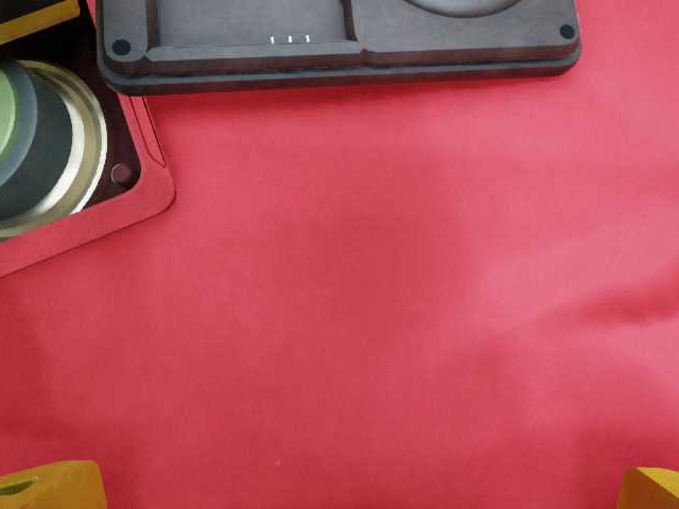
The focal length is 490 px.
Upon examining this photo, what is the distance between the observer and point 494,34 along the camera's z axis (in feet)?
0.36

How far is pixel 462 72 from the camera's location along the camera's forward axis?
0.11m

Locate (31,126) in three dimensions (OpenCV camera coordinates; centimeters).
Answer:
(-6.4, -2.6, 10.4)

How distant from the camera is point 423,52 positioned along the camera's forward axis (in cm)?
10.9

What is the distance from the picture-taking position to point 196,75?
0.351 feet

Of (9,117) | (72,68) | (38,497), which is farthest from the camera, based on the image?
(72,68)

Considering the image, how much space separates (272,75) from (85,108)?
50 millimetres

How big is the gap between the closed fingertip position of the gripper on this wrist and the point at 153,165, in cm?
7.8

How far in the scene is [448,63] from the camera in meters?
0.11

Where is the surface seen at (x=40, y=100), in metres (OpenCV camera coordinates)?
(-0.063, -0.033, 0.107)

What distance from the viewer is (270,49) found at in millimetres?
105

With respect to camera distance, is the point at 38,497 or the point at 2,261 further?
the point at 2,261

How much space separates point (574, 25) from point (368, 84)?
0.162 ft

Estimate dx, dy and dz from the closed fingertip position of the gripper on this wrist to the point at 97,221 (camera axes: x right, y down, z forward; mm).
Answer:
(-57, -49, 22)

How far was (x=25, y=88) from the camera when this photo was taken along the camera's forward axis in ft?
0.34

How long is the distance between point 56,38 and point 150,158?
0.162 ft

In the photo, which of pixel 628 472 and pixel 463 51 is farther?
pixel 463 51

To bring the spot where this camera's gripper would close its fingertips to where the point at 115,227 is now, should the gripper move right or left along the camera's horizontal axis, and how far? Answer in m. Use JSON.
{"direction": "left", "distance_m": 0.056}

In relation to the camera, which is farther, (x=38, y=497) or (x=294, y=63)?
(x=294, y=63)

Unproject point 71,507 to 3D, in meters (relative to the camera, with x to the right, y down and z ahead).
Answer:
(-0.044, 0.042, 0.083)

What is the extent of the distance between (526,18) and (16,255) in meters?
0.13

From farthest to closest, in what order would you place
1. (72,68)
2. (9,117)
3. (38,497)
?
(72,68) > (9,117) > (38,497)

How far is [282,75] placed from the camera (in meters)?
0.11

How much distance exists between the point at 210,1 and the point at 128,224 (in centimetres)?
5.4

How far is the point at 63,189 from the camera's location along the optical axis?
0.12m
